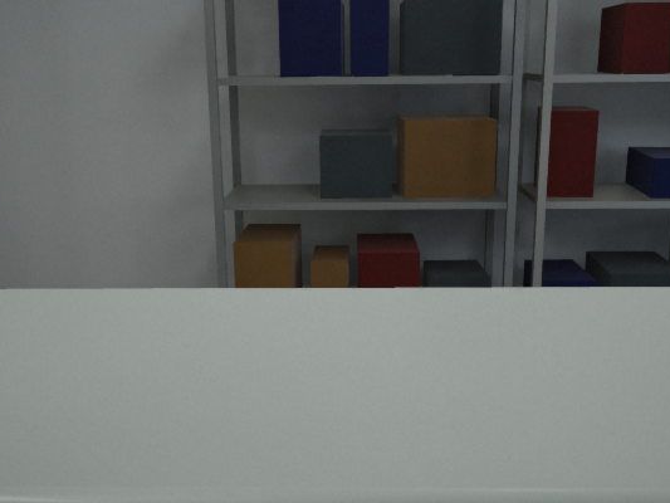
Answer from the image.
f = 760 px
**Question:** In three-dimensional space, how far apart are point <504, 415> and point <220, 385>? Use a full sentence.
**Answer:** The direct distance between point <504, 415> and point <220, 385> works out to 7.4 centimetres.

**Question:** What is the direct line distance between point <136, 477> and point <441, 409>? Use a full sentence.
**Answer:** The distance separating point <136, 477> and point <441, 409> is roughly 7.3 centimetres.

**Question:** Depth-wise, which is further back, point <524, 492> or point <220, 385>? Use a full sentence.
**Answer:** From the camera's viewpoint, the farther of point <524, 492> and point <220, 385> is point <220, 385>.

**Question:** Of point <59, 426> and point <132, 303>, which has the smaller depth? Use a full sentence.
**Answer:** Of point <132, 303> and point <59, 426>, the one nearer the lens is point <59, 426>.

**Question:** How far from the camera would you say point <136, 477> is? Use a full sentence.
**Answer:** In camera coordinates, point <136, 477> has a depth of 15.6 centimetres.

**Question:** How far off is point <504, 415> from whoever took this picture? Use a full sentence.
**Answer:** The z-distance from the camera to point <504, 415> is 18.1 centimetres.

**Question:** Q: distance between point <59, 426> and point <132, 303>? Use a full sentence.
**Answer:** The distance separating point <59, 426> and point <132, 303> is roughly 9.3 centimetres.

